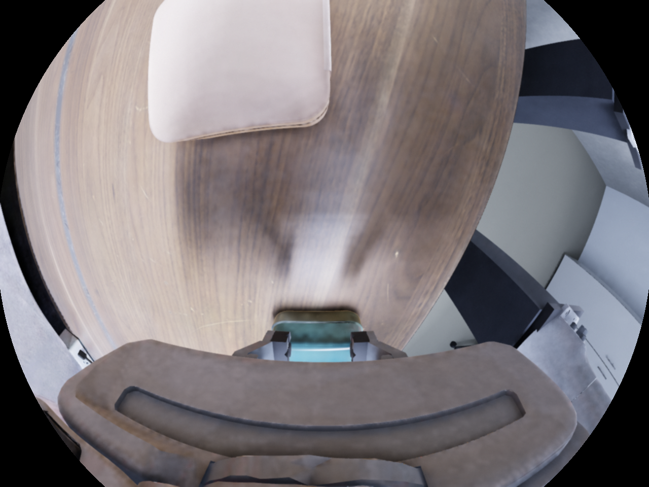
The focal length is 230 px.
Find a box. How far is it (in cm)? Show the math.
Pixel: (295, 315)
Opposite edges: (274, 319), (360, 320)
Size in pixels = sqrt((360 - 274)^2 + (320 - 319)^2) = 86 px
Physical size: about 7.6 cm
Distance = focal length * physical size / size in pixels = 230 * 7.6 / 86 = 20.3 cm
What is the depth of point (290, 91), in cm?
8.1
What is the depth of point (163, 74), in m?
0.070
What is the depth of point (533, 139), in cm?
83.7
